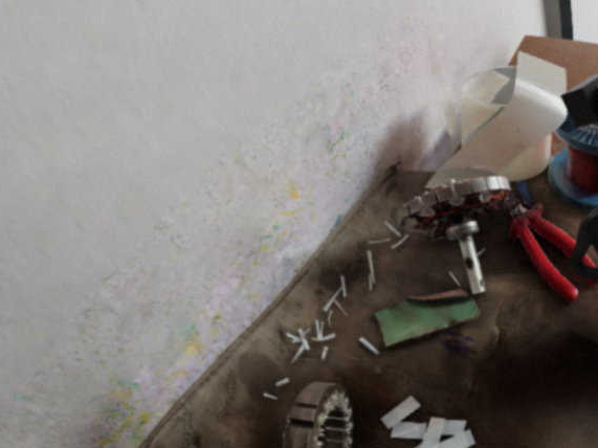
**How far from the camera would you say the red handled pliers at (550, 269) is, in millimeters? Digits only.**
275

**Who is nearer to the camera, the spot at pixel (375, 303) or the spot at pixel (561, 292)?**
spot at pixel (561, 292)

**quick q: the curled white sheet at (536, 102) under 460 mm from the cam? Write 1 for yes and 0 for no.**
1

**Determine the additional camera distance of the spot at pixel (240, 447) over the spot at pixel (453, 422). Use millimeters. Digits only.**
67

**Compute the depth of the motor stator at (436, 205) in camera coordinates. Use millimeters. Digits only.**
300

